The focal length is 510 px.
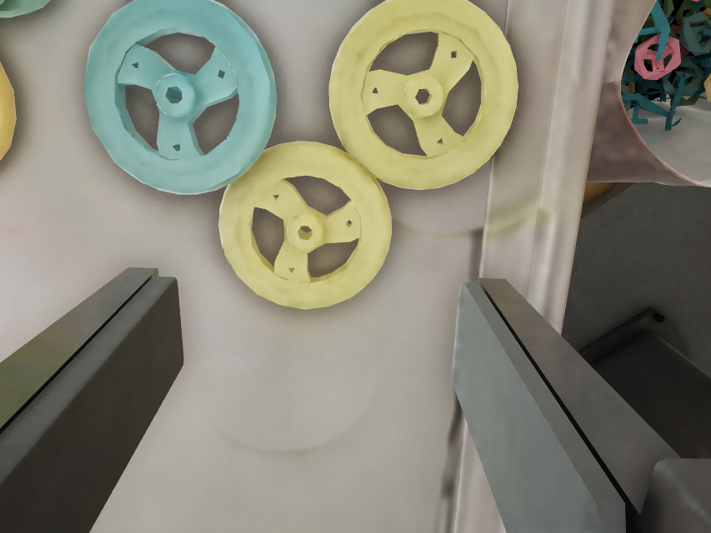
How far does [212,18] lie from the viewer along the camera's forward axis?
3.01 inches

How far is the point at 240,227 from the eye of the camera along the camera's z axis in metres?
0.089

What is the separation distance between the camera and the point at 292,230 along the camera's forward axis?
0.290 ft

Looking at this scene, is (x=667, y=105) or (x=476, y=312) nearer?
(x=476, y=312)

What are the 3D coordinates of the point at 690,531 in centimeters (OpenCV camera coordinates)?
(1.9, 1.5, 2.9)

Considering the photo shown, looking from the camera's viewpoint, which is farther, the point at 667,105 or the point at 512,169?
the point at 667,105

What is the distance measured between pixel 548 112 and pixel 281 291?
56 mm

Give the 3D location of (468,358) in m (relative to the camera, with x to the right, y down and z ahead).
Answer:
(0.015, 0.012, 0.067)

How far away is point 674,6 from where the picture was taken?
0.395 m

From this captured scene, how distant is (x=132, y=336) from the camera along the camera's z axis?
0.185 feet

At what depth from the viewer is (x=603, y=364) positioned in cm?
59.3

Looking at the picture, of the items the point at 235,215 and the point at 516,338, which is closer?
the point at 516,338

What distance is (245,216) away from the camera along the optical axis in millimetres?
88

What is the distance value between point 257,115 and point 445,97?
0.098 feet

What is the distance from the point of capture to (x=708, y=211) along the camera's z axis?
0.559 m

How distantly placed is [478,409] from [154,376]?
4.0 cm

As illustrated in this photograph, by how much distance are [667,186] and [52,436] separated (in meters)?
0.633

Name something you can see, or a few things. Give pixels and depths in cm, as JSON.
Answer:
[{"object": "blue wheel", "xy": [246, 139], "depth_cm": 8.0}, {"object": "yellow wheel", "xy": [340, 282], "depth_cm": 9.3}]
